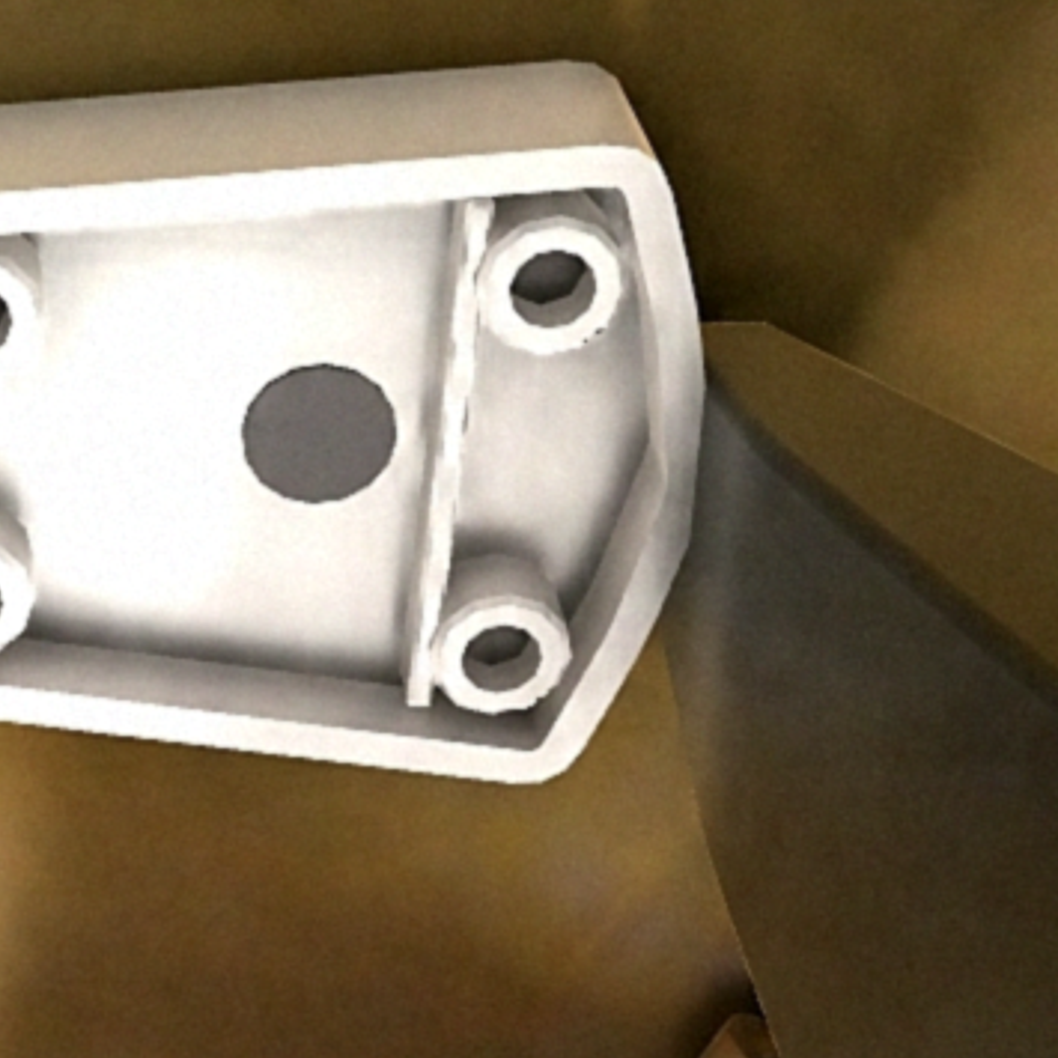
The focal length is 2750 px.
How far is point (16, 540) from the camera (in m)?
0.105
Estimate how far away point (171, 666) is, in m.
0.110
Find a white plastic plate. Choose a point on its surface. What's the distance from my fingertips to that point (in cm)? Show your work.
Where the fingertips would meet: pixel (208, 461), depth ≈ 11.1 cm
White plastic plate: pixel (323, 403), depth ≈ 10.4 cm
Ahead = object depth - fingertip depth = 10.4 - 11.1 = -0.7 cm
Right of the fingertips ≈ 0.4 cm
Down from the fingertips ≈ -0.2 cm
Distance = √(ahead² + right² + down²) = √((-0.7)² + 0.4² + (-0.2)²) = 0.8 cm
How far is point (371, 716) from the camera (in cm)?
10.9
